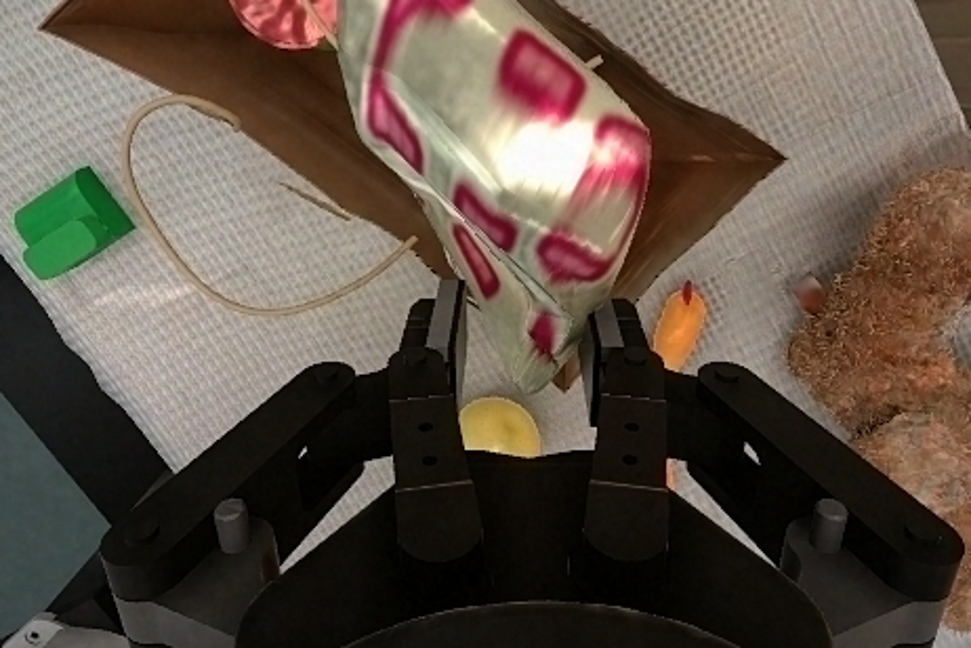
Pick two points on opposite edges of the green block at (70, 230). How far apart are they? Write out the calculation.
Real size ≈ 6.4 cm
Opposite edges: (44, 192), (89, 258)
Apparent size = √((89 - 44)² + (258 - 192)²) = 80 px
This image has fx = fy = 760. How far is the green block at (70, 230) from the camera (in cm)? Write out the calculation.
Depth = focal length · real size / apparent size = 760 · 6.4 / 80 = 60.8 cm
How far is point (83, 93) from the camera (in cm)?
59.0
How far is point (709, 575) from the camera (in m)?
0.111
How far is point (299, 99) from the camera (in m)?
0.476
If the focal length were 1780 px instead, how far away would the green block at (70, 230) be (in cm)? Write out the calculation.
Depth = focal length · real size / apparent size = 1780 · 6.4 / 80 = 142.4 cm
